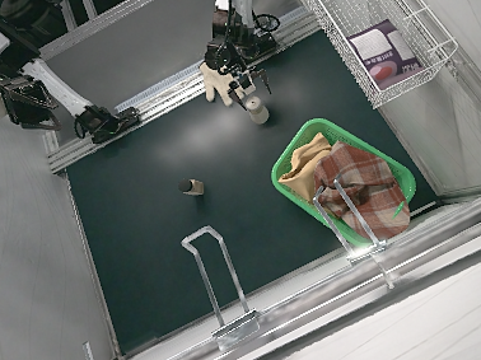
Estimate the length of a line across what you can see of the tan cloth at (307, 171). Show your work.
Actual size: about 20.4 cm
Edges: (296, 193), (325, 138)
Size in pixels = sqrt((325 - 296)^2 + (193 - 138)^2) = 62 px
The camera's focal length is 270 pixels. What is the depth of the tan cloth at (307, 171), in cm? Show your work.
Depth = focal length * actual size / size in pixels = 270 * 20.4 / 62 = 88.8 cm
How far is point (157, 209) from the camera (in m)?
0.97
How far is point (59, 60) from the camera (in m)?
1.19
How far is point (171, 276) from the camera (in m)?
0.91
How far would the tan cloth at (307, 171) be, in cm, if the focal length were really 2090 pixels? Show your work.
Depth = focal length * actual size / size in pixels = 2090 * 20.4 / 62 = 687.7 cm
